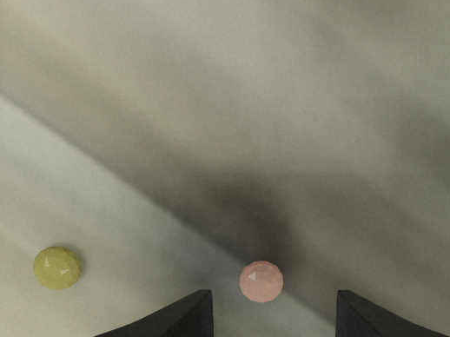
Moving straight along its axis, the tool tip reaches the level of the yellow gemstone seen at (51, 272) after 0.014 m.
From the current fingertip position, point (199, 36) is reached by moving 0.017 m to the left, 0.058 m up and 0.020 m forward.
The separation between the fingertips and the salmon-pink gemstone seen at (258, 289) measures 0.015 m.
Taken left-right from the claw, the yellow gemstone seen at (51, 272) is located 0.054 m to the left.
Along the tool axis, point (362, 64) sits beyond the tool tip by 0.020 m.
The approach depth from the fingertips to point (406, 267) is about 0.021 m.
The lateral move that lines the hand up with point (406, 267) is 0.033 m to the right.
Per the wrist feed, pointing the jaws at point (362, 64) needs a move up.
